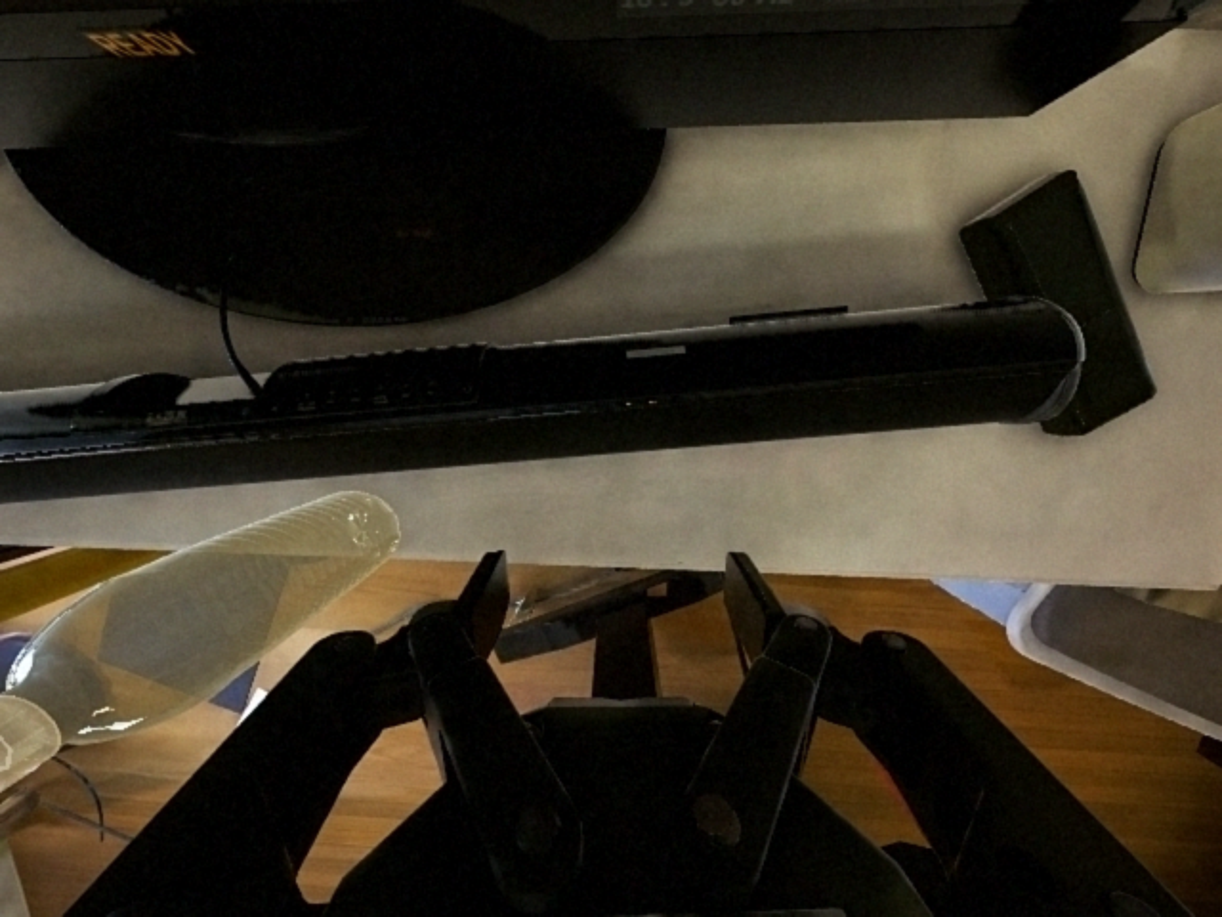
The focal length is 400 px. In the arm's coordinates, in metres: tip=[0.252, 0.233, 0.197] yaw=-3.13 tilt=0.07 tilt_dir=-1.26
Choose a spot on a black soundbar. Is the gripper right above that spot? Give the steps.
Black soundbar: at (417, 396)
Going straight down, the gripper lands at: (617, 474)
Error right in the image ≈ -0.101 m
Error up in the image ≈ 0.061 m
Image right, in the arm's axes = (cos(yaw), sin(yaw)) = (cos(-3.13), sin(-3.13)) = (-1.000, -0.012)
Image up, in the arm's axes = (-sin(yaw), cos(yaw)) = (0.012, -1.000)
Move = error right · image right + error up · image up = -0.101 · (-1.000, -0.012) + 0.061 · (0.012, -1.000) = (0.102, -0.060) m
Goal = tip + move = (0.252, 0.233) + (0.102, -0.060) = (0.354, 0.173) m
Distance to move = √(0.102² + (-0.060)²) = 0.118 m
Lined up (within 0.02 m)? 0.118 ≥ 0.02, so no
